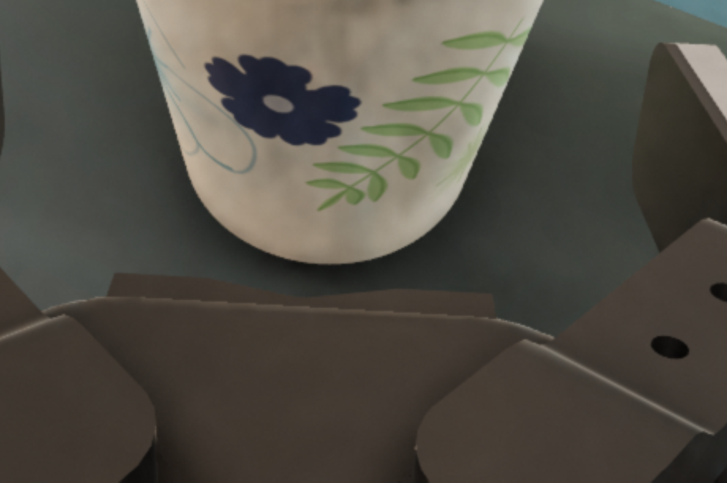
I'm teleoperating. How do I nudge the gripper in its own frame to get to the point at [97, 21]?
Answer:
left: 47 mm / down: 19 mm / forward: 67 mm
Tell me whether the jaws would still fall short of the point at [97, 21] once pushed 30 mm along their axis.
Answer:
yes
